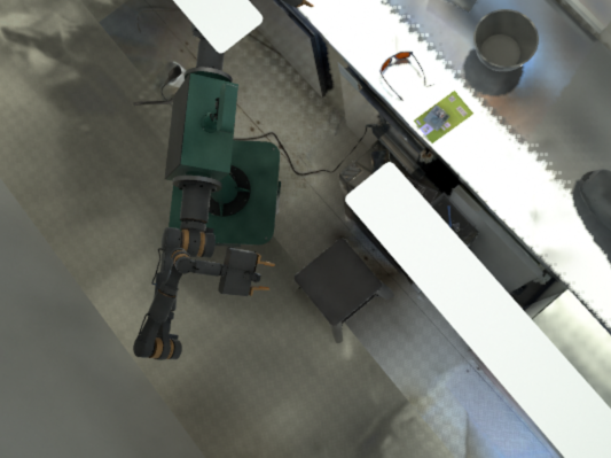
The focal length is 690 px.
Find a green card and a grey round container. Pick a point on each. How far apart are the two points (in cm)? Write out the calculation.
Green card: at (455, 110), depth: about 249.7 cm
Grey round container: at (508, 33), depth: about 253.7 cm
Offset in the image plane: about 35.4 cm
Depth offset = 253.7 - 249.7 = 4.0 cm
Straight-line distance = sqrt(offset in the image plane^2 + depth offset^2) = sqrt(35.4^2 + 4.0^2) = 35.6 cm
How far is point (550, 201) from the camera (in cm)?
240.9
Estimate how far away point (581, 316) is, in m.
2.320
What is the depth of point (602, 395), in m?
2.267
